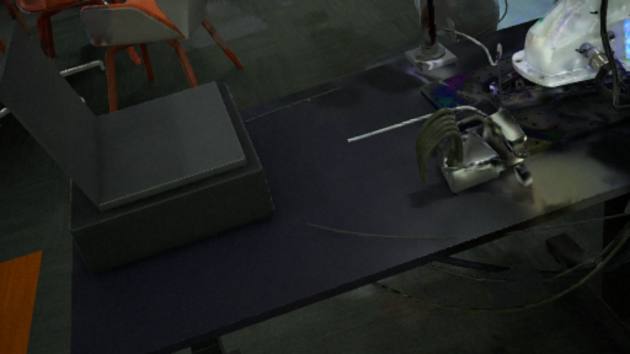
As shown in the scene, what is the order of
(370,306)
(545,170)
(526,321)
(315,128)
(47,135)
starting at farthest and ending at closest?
(370,306) → (526,321) → (315,128) → (545,170) → (47,135)

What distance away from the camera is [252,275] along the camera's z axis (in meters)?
1.031

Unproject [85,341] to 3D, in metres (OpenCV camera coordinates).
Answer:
(-0.327, 0.234, 0.986)

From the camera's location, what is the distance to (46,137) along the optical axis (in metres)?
1.010

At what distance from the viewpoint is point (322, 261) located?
1029 mm

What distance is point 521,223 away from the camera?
1.017 meters

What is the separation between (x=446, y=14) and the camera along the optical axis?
6.873 feet

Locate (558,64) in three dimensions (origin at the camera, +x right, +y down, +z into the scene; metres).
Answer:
(0.424, -0.196, 1.207)

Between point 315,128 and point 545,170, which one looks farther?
point 315,128

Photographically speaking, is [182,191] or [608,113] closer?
[182,191]

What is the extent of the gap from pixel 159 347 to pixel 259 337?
46.71 inches

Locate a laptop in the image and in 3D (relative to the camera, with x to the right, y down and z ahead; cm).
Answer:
[161, 151], at (-25.6, -4.2, 115.9)

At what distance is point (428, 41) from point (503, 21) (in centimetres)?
82.6

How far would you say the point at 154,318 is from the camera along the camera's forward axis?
3.269ft

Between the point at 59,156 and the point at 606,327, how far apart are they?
151.9 cm

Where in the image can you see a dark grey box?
(198, 208)

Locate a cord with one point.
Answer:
(465, 119)

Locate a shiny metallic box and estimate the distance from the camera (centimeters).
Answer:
[510, 130], 111.3 centimeters

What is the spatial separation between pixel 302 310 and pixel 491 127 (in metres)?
1.195

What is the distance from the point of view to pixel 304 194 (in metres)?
1.174

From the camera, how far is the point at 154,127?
1.236 metres
